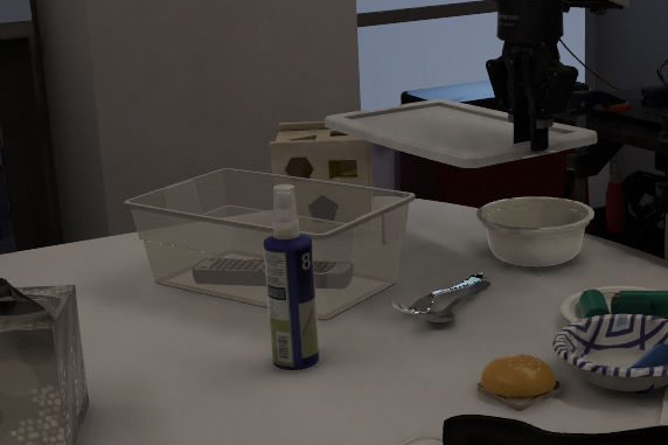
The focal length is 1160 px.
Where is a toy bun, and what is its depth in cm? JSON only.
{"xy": [499, 376], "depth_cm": 112.7}
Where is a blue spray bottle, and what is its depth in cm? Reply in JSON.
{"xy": [289, 343], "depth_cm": 121.5}
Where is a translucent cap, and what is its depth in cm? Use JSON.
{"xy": [284, 197], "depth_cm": 118.6}
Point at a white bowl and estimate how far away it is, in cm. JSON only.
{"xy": [536, 217], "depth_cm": 160.3}
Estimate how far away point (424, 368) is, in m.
1.22
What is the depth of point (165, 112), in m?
2.83
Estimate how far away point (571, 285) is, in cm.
143.6
